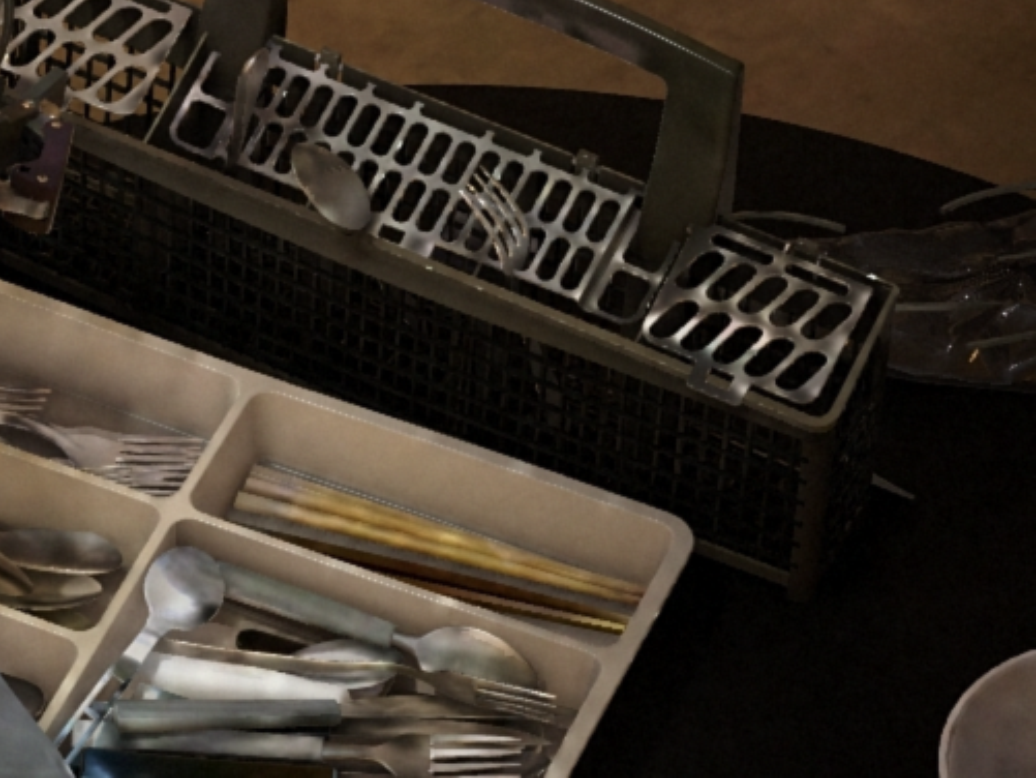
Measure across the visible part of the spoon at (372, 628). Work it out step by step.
Actual span ≈ 15.0 cm
Opposite edges: (223, 589), (535, 672)
Apparent span = √((535 - 223)² + (672 - 589)²) = 323 px
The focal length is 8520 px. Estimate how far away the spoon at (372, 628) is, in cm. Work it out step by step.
Depth = focal length · actual span / apparent span = 8520 · 15.0 / 323 = 395.7 cm
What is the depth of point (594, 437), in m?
3.99
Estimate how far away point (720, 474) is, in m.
3.90
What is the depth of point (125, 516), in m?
3.91
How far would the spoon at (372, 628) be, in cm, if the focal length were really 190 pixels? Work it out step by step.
Depth = focal length · actual span / apparent span = 190 · 15.0 / 323 = 8.8 cm
